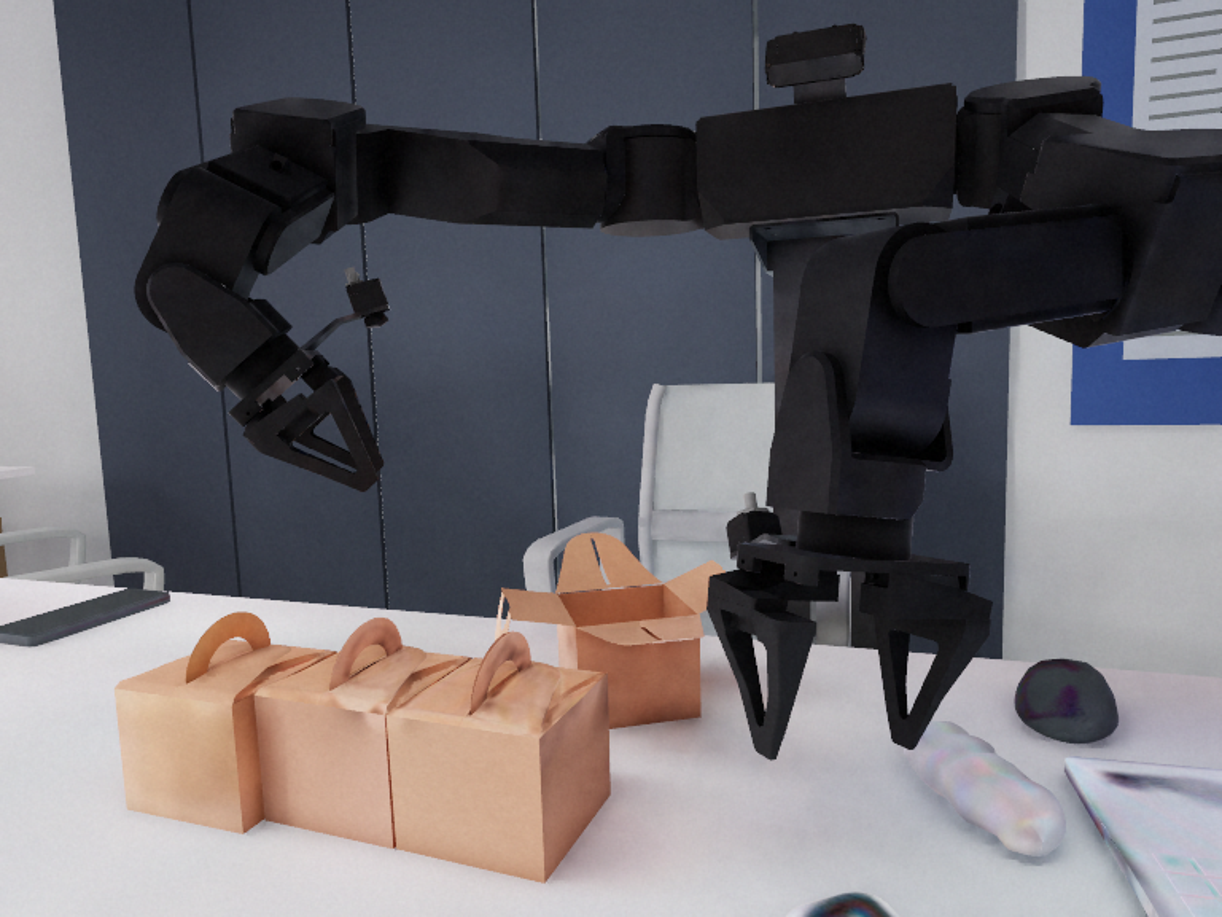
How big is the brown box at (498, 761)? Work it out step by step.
Actual size ~ 12.5 cm
Edge pixels: (496, 640), (501, 873)
Size in the image = sqrt((501 - 496)**2 + (873 - 640)**2) = 233 px
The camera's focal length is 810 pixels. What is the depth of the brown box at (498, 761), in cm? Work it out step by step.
Depth = focal length * actual size / size in the image = 810 * 12.5 / 233 = 43.5 cm
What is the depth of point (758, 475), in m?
1.884
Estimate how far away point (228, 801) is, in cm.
48.9
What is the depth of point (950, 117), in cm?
79.4
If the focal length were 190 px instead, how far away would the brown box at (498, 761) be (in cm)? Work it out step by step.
Depth = focal length * actual size / size in the image = 190 * 12.5 / 233 = 10.2 cm
